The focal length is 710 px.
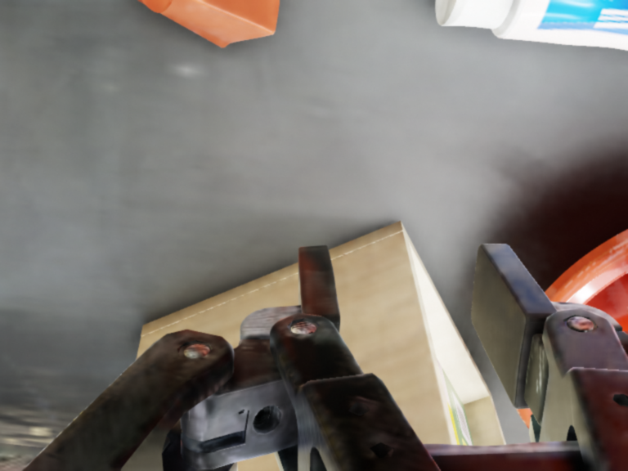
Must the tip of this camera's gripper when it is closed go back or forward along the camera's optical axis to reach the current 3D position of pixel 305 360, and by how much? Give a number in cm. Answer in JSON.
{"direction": "back", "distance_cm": 5.8}

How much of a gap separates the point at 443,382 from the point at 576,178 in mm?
121

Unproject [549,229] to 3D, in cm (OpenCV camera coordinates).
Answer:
(11.1, -0.3, 33.5)

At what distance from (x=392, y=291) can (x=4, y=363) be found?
21.7 centimetres

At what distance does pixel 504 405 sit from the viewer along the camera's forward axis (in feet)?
1.36

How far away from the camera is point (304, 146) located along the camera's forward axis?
11.90 inches

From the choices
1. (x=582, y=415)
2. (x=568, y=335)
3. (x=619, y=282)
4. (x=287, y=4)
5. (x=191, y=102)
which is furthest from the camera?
(x=619, y=282)

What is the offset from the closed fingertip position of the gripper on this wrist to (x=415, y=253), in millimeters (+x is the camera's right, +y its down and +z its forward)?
(27, -2, 159)

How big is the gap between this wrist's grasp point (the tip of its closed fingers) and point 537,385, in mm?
49

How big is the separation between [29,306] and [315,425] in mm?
291

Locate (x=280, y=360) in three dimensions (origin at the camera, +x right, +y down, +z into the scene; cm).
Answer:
(-0.5, 2.1, 11.7)

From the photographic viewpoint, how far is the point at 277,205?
1.051 feet

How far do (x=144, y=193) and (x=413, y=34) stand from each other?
13.4 cm

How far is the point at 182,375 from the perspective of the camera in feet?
0.36

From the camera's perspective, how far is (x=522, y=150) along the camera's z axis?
308 mm

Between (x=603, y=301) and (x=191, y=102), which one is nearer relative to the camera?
(x=191, y=102)

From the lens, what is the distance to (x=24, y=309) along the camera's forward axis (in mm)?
353

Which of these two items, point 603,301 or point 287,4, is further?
point 603,301

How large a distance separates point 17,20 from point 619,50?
0.23 meters

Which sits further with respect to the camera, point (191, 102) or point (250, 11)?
point (191, 102)

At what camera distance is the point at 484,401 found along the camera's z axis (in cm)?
39.2

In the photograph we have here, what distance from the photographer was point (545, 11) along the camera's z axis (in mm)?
234

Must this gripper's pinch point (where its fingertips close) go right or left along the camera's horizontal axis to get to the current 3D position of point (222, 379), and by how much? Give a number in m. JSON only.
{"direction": "left", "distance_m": 0.035}

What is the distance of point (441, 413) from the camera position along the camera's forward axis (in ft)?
0.79

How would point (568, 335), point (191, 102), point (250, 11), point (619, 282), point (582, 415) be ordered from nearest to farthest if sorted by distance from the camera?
point (582, 415) → point (568, 335) → point (250, 11) → point (191, 102) → point (619, 282)

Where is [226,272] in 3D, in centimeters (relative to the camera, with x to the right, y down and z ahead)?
(-4.3, 1.8, 34.3)
